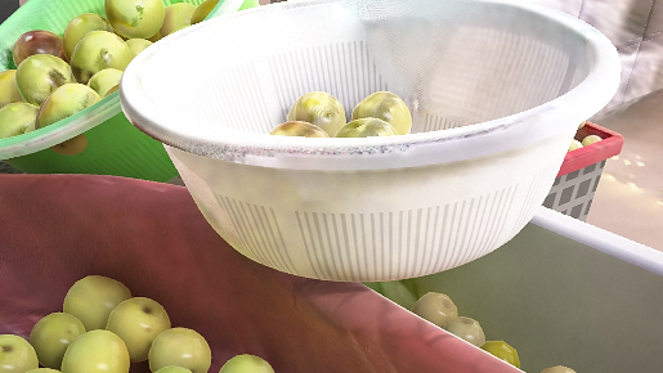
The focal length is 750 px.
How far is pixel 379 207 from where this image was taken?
30.8 cm

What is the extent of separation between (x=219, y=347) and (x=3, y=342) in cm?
11.8

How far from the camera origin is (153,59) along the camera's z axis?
0.402m

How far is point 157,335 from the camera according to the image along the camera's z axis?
1.402 ft

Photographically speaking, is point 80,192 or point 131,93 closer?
point 131,93

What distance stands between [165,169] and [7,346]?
0.178 metres

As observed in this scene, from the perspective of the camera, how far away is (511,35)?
45.4cm

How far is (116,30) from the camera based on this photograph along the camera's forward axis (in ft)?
2.061

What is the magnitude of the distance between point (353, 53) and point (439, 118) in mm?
73

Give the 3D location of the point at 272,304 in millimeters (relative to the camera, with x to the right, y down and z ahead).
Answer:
(-31, 62, 396)

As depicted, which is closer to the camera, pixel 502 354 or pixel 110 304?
pixel 502 354

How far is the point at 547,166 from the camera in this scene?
1.107 feet

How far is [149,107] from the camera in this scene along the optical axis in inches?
12.98

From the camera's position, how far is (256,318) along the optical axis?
0.412 metres

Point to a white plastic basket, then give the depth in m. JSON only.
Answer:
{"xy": [487, 77], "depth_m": 0.470}

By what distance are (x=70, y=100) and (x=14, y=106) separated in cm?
10.0

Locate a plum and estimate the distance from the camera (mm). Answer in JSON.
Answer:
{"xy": [89, 358], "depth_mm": 394}

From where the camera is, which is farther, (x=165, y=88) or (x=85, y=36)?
(x=85, y=36)

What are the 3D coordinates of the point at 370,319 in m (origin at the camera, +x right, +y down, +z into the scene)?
(0.018, 0.061, 0.341)
